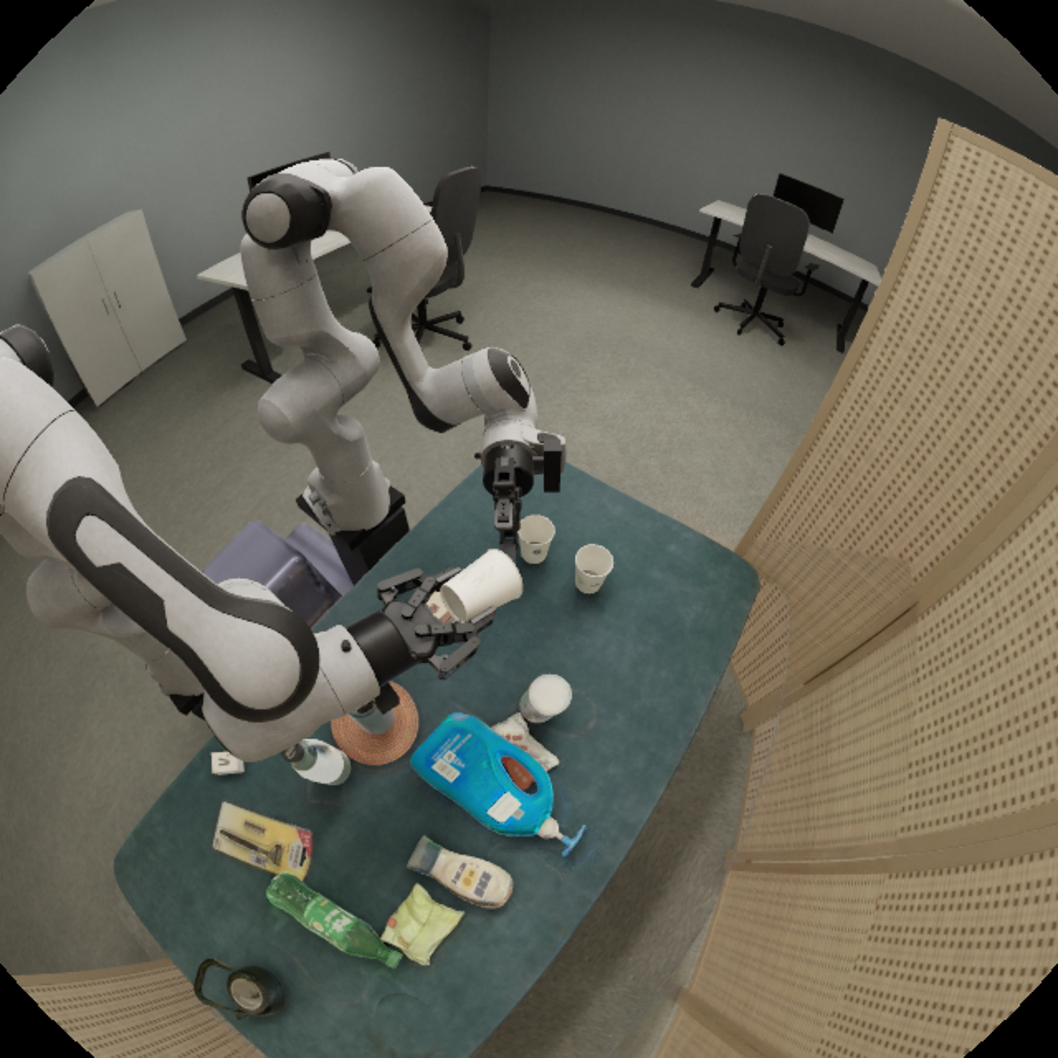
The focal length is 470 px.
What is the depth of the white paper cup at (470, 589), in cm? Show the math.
Actual size ≈ 10.1 cm
Opposite edges: (444, 603), (517, 567)
Size in the image = √((517 − 444)² + (603 − 567)²) = 81 px
Distance = focal length × actual size ÷ size in the image = 470 × 10.1 ÷ 81 = 58.6 cm
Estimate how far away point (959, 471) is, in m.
0.604
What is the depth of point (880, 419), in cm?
77.6
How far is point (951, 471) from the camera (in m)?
0.623
